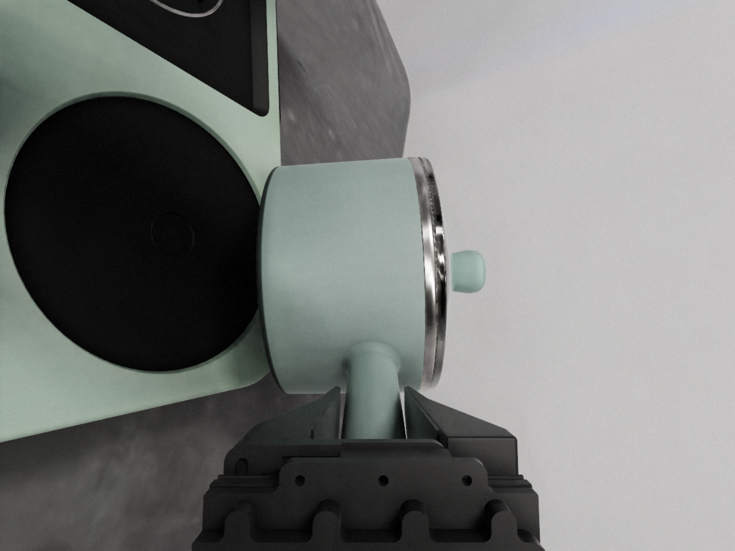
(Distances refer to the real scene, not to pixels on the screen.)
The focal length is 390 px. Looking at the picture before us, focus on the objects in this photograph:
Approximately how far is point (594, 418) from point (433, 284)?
0.307 metres

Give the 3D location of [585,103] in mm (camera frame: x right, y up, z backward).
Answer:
(333, 263, -595)

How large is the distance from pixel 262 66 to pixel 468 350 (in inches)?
14.81

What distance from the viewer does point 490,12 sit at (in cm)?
84.1

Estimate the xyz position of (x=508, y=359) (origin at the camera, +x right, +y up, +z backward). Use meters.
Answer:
(0.165, -0.098, -0.457)

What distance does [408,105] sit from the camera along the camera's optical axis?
30.50 inches

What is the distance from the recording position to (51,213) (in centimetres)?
17.5

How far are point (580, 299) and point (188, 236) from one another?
1.377 feet

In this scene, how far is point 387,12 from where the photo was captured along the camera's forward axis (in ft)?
3.540

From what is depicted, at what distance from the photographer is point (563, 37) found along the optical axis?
0.693 m

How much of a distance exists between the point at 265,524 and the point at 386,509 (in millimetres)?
29

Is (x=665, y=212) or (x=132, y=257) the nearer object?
(x=132, y=257)

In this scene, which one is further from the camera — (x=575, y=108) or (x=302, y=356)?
(x=575, y=108)

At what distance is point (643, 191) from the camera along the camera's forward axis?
48.3 centimetres

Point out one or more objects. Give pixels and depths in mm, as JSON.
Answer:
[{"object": "mint green pot", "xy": [315, 231], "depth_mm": 199}, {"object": "clear pot lid", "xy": [460, 264], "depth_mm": 260}]

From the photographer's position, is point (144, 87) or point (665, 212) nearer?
point (144, 87)

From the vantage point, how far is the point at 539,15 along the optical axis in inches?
29.81

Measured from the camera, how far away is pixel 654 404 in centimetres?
37.2
